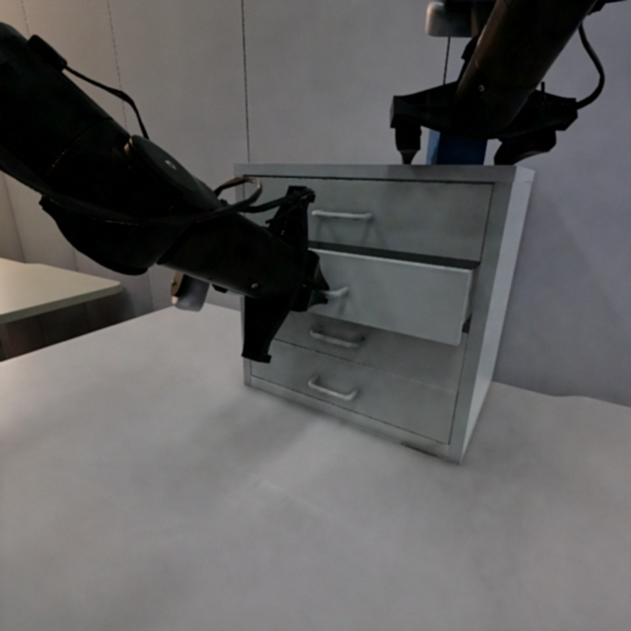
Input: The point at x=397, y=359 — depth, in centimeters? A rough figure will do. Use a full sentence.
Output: The distance from the camera to the point at x=397, y=359 is 48 cm.
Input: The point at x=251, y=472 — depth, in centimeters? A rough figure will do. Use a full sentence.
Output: The distance from the camera to the point at x=251, y=472 is 46 cm.
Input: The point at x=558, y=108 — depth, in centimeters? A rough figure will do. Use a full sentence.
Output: The distance from the camera to the point at x=558, y=108 is 32 cm.
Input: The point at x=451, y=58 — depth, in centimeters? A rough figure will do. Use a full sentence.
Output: The distance from the camera to the point at x=451, y=58 is 60 cm.
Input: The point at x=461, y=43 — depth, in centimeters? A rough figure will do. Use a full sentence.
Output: The distance from the camera to the point at x=461, y=43 is 59 cm.
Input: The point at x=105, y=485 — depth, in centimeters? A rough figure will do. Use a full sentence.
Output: The distance from the camera to the point at x=105, y=485 is 43 cm.
